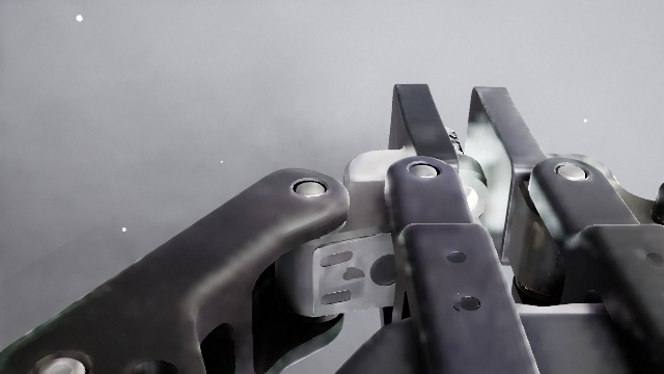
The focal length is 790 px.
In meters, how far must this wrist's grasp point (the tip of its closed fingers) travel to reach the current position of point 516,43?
0.063

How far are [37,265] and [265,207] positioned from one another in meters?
0.133

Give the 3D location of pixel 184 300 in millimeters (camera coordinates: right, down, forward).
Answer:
(-18, 14, 94)

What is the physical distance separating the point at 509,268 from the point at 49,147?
13.5cm

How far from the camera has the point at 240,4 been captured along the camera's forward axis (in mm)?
215

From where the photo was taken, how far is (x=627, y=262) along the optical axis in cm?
9.7

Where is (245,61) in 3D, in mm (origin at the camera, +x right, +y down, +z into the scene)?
(-24, -35, 217)

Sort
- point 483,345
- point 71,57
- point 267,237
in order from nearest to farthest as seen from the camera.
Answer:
point 483,345 < point 267,237 < point 71,57

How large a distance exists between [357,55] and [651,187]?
9.3cm

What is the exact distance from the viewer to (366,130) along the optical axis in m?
0.221

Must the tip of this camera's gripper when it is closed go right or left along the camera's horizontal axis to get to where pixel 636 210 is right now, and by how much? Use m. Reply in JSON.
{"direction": "right", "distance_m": 0.025}

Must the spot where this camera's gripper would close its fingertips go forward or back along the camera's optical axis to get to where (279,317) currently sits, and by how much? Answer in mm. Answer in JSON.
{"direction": "back", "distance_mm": 43}

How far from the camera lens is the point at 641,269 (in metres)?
0.096

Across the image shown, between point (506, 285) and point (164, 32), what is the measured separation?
15.0 cm

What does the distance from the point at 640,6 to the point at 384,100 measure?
0.249 feet

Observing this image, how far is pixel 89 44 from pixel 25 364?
147 millimetres

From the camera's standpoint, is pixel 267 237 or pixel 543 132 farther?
pixel 543 132

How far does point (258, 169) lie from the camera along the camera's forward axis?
0.221 m

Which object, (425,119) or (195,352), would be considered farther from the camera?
(425,119)

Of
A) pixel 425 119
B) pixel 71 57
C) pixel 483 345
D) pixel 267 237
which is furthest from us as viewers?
pixel 71 57

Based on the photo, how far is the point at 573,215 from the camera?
0.113m

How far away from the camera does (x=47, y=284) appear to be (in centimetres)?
22.3

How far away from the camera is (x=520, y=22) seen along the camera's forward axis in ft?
0.717

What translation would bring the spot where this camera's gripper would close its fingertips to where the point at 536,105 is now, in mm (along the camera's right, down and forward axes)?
(34, -10, 52)

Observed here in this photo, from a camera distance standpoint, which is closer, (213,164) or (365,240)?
(365,240)

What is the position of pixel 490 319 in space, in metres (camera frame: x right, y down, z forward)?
(0.017, 0.014, 0.086)

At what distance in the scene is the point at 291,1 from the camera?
0.707 ft
